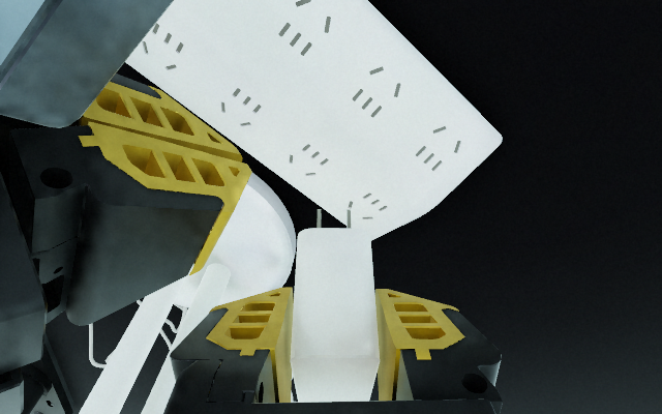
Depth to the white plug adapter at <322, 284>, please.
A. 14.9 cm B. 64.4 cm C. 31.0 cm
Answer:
A.
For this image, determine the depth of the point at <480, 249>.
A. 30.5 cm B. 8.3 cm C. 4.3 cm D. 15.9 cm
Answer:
A.
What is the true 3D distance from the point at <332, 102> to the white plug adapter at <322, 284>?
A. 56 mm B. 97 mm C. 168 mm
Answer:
B.
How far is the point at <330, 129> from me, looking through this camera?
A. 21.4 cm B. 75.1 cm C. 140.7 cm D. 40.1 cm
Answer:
A.
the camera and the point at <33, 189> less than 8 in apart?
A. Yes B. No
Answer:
A.
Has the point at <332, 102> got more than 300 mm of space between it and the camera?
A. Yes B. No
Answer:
B.
